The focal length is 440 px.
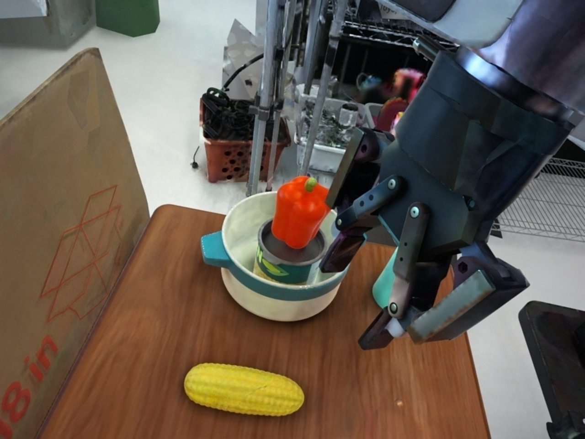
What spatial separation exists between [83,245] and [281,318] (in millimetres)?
190

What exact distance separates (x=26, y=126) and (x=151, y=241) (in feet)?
0.558

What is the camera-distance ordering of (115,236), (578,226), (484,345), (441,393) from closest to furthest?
(441,393) < (115,236) < (484,345) < (578,226)

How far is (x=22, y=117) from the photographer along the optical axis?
31.2cm

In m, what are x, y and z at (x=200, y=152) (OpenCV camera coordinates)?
(-0.390, -0.287, 1.866)

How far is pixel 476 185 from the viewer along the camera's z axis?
0.208 meters

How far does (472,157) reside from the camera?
0.662 feet

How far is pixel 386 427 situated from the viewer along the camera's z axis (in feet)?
1.155

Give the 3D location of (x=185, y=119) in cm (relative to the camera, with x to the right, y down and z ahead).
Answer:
(-49.8, -46.7, 203.7)

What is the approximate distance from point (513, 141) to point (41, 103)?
324mm

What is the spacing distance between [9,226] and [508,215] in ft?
6.280

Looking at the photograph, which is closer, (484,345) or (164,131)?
(484,345)

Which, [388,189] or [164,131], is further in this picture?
[164,131]

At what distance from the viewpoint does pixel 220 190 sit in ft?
5.589

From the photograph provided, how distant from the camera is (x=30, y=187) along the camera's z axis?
0.322 metres

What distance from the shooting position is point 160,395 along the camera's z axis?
34.0 cm

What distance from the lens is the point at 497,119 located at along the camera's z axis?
0.623ft
